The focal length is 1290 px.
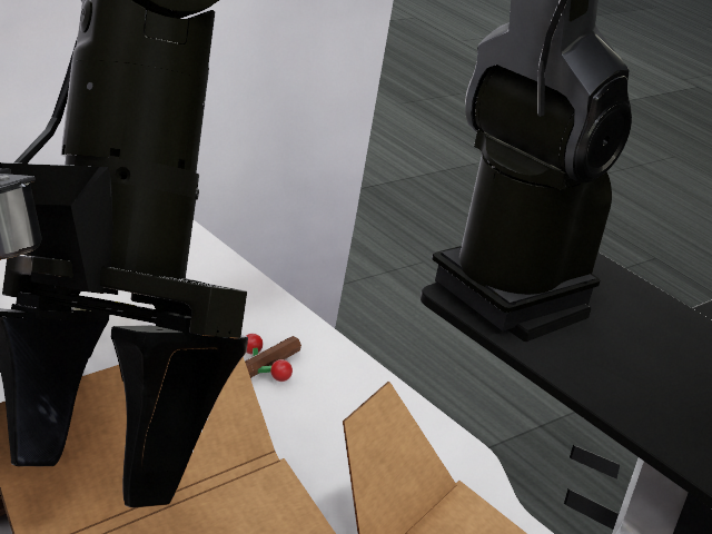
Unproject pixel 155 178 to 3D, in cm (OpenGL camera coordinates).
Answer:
(-8.1, 3.6, -52.1)

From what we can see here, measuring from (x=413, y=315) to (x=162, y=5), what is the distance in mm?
1878

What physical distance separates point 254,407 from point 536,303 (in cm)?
25.1

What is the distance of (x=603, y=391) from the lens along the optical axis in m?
0.837

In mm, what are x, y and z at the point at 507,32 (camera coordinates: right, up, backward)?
(95, 146, -806)

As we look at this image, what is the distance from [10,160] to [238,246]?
26.0 centimetres

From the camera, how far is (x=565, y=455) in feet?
6.812

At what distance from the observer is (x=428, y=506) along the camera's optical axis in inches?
27.15

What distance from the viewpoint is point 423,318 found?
7.783 ft

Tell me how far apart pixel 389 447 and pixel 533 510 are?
131.8 centimetres

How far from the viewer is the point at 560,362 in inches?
33.81

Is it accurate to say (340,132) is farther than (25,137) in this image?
Yes

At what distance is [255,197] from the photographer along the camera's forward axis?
3.709ft

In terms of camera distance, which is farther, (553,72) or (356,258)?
(356,258)

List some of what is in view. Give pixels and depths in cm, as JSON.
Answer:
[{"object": "twig", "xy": [270, 361], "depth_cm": 82.0}]

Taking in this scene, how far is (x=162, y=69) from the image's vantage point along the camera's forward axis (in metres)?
0.521

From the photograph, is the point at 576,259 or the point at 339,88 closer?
the point at 576,259

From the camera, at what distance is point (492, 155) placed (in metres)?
0.846
